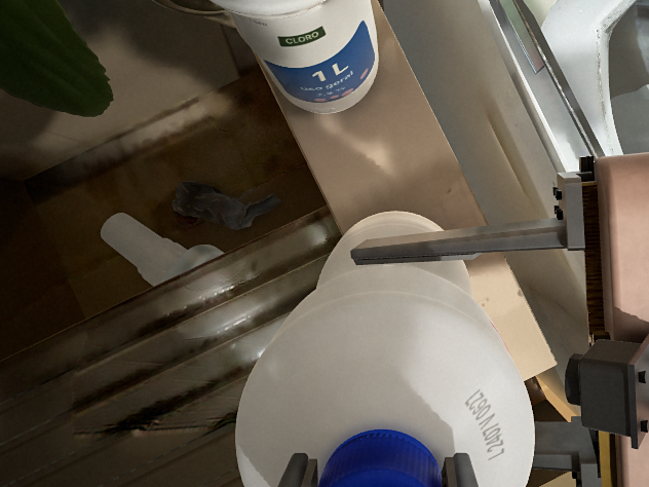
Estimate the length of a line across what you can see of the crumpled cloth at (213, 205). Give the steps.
True size ≈ 12.8 cm
Endpoints: (174, 199), (264, 213)
Size in pixels = sqrt((264 - 174)^2 + (213 - 199)^2) = 91 px
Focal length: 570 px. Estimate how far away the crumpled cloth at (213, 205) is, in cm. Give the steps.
Depth = focal length * true size / size in pixels = 570 * 12.8 / 91 = 80.2 cm
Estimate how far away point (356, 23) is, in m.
0.299
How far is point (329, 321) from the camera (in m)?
0.160
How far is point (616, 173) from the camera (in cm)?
20.8
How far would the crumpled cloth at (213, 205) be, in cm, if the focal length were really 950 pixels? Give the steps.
Depth = focal length * true size / size in pixels = 950 * 12.8 / 91 = 133.6 cm
